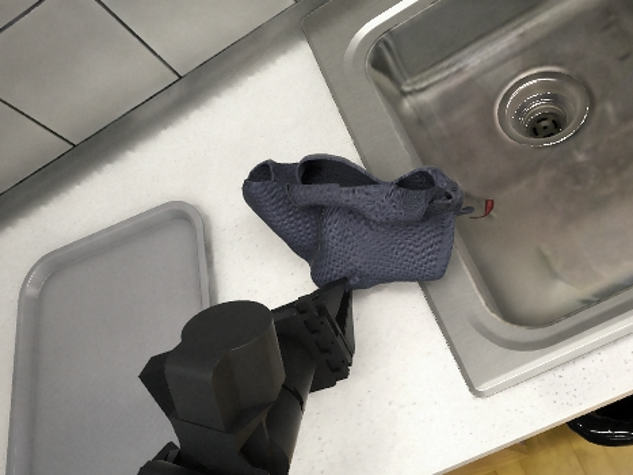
* **estimated depth of the dark towel located at (373, 251):** 21.0 in
* **front-most of the spot at pixel (544, 471), the spot at pixel (33, 193):** The spot at pixel (33, 193)
* **lens-to-spot at pixel (221, 358) distance:** 13.1 in
* **straight-line distance the dark towel located at (373, 251) to the spot at pixel (33, 193):** 24.8 in
* **the spot at pixel (171, 144) observed depth:** 32.4 in
* **Euclidean distance the spot at pixel (221, 358) to the spot at pixel (544, 471):** 44.2 in
